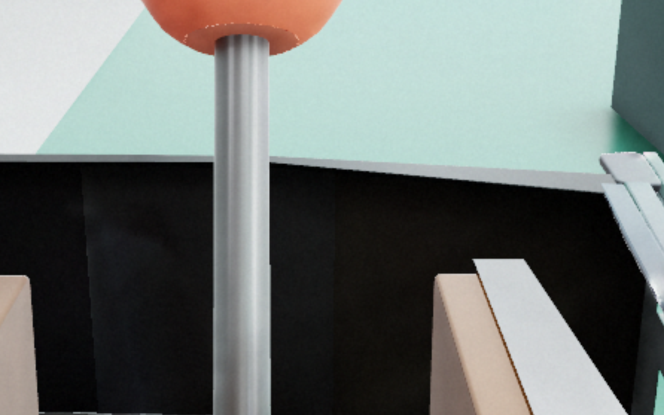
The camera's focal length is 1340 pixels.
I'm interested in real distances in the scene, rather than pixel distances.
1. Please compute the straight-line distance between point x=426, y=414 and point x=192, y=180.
Just about 83 millimetres.
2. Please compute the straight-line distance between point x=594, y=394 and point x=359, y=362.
Just about 257 millimetres.
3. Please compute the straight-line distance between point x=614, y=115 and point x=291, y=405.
Just about 608 millimetres.
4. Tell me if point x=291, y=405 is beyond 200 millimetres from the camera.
yes
